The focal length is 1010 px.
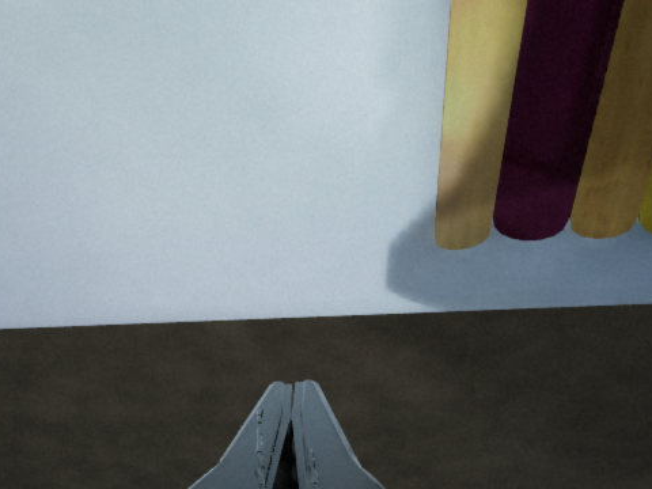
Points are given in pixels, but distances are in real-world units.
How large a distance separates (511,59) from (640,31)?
1.7 centimetres

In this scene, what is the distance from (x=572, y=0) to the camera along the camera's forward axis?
0.134 m

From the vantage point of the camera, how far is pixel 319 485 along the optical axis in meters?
0.100

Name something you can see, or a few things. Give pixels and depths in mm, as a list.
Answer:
- long stick [481, 61]: 142 mm
- magenta stick [552, 95]: 146 mm
- plain natural wood popsicle stick [630, 143]: 152 mm

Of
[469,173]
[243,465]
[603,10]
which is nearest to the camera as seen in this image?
[243,465]

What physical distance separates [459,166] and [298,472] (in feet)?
0.219

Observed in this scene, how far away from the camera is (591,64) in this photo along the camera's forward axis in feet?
0.466

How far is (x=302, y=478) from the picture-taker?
0.104 m

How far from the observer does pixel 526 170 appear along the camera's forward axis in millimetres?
157

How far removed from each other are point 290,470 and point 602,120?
68 mm

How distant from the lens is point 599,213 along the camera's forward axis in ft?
0.538

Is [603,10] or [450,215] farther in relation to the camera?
[450,215]

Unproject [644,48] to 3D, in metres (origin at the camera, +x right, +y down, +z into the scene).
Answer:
(0.044, -0.027, 0.139)

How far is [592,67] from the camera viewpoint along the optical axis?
0.142 metres

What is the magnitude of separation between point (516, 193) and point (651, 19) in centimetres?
3.6

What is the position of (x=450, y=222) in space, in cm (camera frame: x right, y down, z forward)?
(2.0, -0.4, 16.6)

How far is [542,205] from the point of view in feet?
0.535

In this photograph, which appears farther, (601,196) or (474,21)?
(601,196)
